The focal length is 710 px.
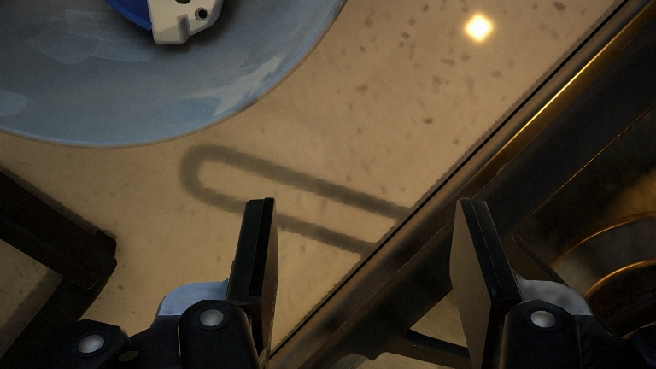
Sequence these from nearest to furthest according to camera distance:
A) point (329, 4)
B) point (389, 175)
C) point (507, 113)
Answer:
point (329, 4), point (507, 113), point (389, 175)

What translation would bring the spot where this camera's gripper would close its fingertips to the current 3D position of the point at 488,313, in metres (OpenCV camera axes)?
(0.021, 0.012, -0.036)

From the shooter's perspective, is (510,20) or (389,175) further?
(389,175)

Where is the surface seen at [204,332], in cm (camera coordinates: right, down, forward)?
(-2.0, 2.4, 11.4)

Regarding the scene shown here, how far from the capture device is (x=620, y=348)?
0.119 metres

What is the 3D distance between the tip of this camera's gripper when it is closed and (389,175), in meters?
0.173

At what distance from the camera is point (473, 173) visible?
320mm

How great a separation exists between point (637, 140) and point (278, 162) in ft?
0.578

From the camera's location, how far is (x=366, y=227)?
350 millimetres

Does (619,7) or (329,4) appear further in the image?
(619,7)

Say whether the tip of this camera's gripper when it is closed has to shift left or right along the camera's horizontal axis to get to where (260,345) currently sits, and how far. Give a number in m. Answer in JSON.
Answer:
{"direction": "left", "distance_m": 0.020}

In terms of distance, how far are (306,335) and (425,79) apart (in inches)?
5.99

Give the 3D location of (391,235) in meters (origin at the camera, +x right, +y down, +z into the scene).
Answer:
(0.031, 0.025, 0.350)

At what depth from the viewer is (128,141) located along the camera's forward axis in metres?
0.212

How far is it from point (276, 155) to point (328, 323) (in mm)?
96

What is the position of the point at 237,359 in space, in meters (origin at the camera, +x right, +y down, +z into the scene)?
(-0.014, 0.027, 0.109)

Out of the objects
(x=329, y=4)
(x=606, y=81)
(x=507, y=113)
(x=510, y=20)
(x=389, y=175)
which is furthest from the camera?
(x=389, y=175)

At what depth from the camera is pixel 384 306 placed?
0.326 m

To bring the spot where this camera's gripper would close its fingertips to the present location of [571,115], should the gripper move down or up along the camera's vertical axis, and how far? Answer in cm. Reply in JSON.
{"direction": "up", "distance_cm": 3.8}

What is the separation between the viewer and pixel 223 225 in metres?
0.357

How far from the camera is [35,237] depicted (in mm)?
333

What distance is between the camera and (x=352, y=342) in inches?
13.25

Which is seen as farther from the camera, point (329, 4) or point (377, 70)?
point (377, 70)

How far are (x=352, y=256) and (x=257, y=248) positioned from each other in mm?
224

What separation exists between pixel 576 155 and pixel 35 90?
0.646 feet

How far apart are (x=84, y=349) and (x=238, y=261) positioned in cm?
3.4

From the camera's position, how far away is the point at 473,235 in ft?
0.469
